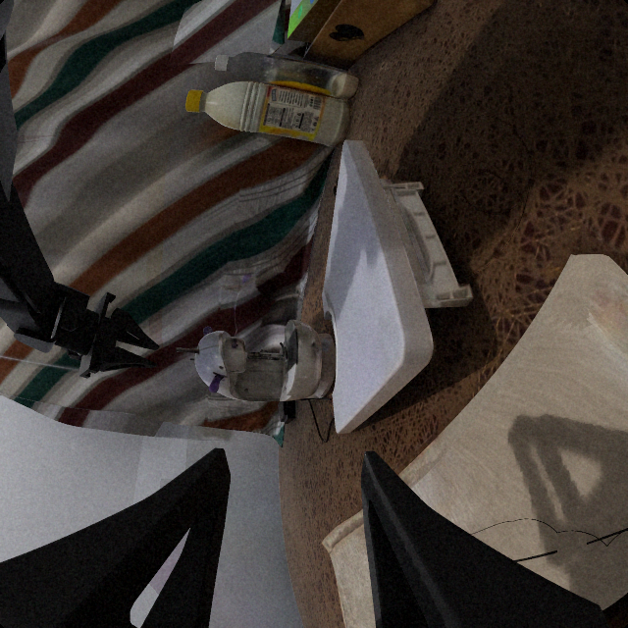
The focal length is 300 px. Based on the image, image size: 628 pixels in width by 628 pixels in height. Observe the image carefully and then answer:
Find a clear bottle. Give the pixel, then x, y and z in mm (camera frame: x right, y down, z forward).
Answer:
[326, 84], at (18, -345, 367)

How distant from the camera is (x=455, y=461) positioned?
6.56 inches

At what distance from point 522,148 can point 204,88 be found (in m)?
0.521

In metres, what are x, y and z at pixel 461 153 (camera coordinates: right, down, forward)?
(0.108, -0.117, 0.183)

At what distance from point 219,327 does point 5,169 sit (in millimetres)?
539

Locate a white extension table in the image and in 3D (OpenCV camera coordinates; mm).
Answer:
(369, 316), at (35, 2, 191)

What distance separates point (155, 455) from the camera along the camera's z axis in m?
0.741

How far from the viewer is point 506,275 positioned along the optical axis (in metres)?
0.149

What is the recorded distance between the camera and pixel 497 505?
125mm

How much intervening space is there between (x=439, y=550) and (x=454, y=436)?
0.525 ft

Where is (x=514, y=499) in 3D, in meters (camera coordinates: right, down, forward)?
(0.106, 0.099, 0.115)

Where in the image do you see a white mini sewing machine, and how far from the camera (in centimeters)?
[218, 355], 34.4 centimeters

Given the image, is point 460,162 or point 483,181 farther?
point 460,162

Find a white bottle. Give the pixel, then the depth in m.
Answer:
(247, 109), 0.370 m

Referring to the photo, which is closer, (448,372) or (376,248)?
(376,248)

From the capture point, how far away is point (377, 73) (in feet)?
1.037

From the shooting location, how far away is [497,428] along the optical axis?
140 mm

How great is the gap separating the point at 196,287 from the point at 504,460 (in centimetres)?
57.0

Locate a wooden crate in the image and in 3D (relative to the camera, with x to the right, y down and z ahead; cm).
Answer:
[370,18], at (6.9, -35.9, 24.0)

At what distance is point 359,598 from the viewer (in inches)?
9.34

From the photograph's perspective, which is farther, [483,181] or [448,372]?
[448,372]

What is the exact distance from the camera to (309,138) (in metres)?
0.433
